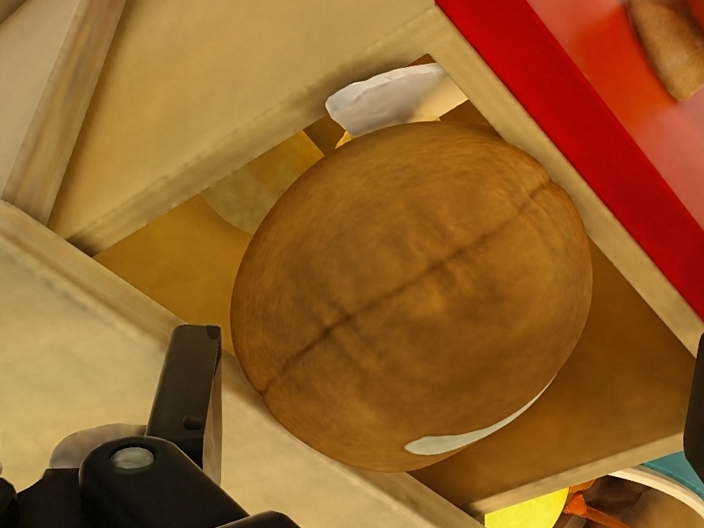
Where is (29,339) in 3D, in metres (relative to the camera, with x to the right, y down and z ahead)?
(-0.054, 0.013, 0.176)

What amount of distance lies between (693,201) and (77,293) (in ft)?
0.322

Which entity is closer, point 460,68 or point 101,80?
point 460,68

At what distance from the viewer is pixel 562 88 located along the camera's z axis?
149 millimetres

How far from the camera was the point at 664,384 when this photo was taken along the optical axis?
0.709 feet

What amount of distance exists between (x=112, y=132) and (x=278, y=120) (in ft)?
0.154

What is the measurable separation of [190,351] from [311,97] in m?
0.040

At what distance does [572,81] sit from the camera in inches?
5.82

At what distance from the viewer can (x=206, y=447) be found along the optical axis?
13.1cm

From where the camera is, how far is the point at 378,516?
212mm

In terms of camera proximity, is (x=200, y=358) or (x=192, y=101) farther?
(x=192, y=101)

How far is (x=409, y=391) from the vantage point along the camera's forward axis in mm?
152

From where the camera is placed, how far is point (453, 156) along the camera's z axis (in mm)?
149

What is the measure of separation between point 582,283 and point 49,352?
88 mm

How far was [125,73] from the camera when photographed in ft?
0.663

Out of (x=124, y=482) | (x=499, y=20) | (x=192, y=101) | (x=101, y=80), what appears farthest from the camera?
(x=101, y=80)

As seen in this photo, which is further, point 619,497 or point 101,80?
point 619,497

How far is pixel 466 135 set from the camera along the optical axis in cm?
15.5

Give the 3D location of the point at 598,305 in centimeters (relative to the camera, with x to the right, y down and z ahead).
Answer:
(5.4, 0.9, 24.0)

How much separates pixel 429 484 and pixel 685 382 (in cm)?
6.1

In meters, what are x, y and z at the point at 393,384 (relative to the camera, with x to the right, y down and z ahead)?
(0.006, 0.017, 0.152)

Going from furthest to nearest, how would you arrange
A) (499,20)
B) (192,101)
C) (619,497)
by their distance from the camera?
(619,497), (192,101), (499,20)
